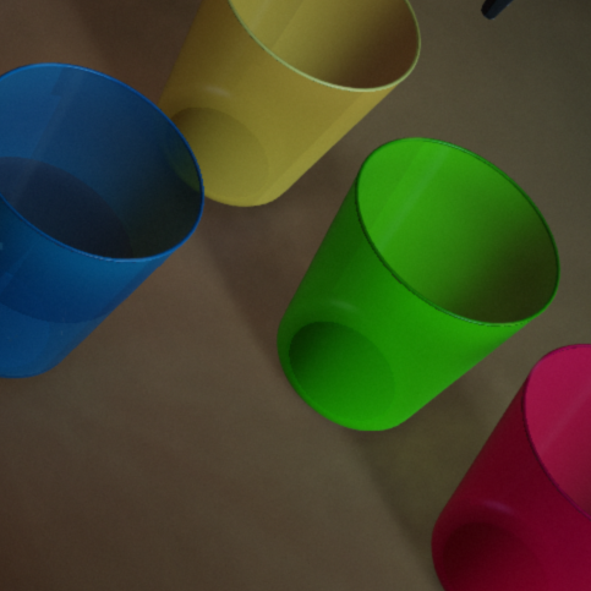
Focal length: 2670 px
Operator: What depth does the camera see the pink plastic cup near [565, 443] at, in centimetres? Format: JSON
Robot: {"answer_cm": 90.7}
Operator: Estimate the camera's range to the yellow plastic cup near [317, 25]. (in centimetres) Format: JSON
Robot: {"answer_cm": 96.4}
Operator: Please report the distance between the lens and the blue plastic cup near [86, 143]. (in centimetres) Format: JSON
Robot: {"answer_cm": 86.1}
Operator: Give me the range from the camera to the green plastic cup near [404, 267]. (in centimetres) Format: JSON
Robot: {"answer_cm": 93.8}
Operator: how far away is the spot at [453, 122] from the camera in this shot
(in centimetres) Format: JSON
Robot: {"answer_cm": 104.7}
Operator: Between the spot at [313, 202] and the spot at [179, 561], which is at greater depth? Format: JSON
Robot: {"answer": "spot at [313, 202]"}
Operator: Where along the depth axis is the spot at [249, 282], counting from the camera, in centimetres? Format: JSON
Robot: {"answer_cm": 94.2}
